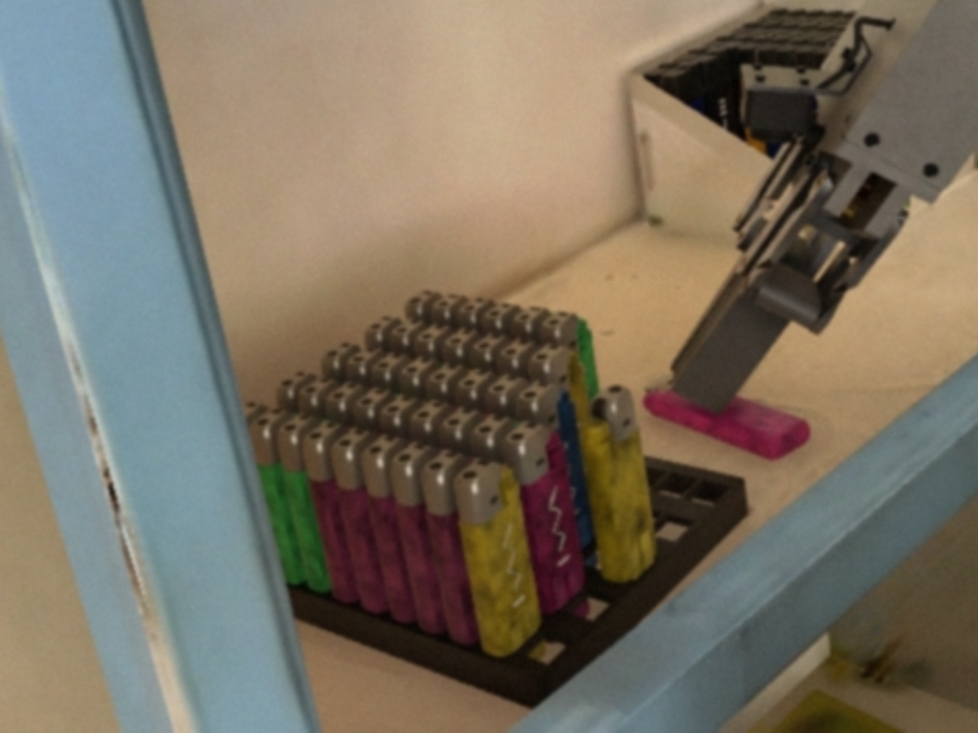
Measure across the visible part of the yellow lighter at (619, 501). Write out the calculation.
True size: about 6.8 cm
Edge pixels: (602, 390), (632, 578)
Apparent size = sqrt((632 - 602)^2 + (578 - 390)^2) = 190 px
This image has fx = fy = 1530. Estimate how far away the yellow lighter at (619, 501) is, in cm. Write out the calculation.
Distance = focal length * true size / apparent size = 1530 * 6.8 / 190 = 54.8 cm
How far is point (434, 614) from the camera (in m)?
0.51
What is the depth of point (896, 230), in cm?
54.7
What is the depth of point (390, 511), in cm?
51.1
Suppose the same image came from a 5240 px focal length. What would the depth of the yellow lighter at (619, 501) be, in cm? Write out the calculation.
Distance = focal length * true size / apparent size = 5240 * 6.8 / 190 = 187.5 cm
